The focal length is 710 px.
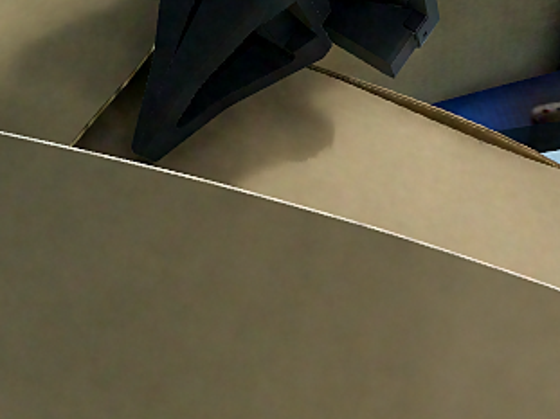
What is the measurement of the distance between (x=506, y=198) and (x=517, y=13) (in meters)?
0.228

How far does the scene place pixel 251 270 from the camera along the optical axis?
0.094 meters

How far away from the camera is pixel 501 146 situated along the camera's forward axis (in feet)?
0.954

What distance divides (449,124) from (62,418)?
8.94 inches

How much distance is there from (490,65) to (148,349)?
0.444m

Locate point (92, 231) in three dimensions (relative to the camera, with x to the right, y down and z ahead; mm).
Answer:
(-26, 3, 97)

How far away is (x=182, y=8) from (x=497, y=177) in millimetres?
143

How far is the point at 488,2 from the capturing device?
17.07 inches

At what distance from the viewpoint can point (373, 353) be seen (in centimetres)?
9.3

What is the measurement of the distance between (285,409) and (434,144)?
0.673 feet

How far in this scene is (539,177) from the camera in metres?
0.284

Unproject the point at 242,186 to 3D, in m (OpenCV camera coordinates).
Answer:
(-0.013, -0.008, 0.248)

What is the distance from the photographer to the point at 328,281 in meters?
0.092

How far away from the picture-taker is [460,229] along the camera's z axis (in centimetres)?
25.7

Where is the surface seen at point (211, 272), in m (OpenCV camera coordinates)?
(-0.009, 0.008, 0.095)

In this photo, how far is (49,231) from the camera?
98 mm

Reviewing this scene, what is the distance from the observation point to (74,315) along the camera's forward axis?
9.9 cm
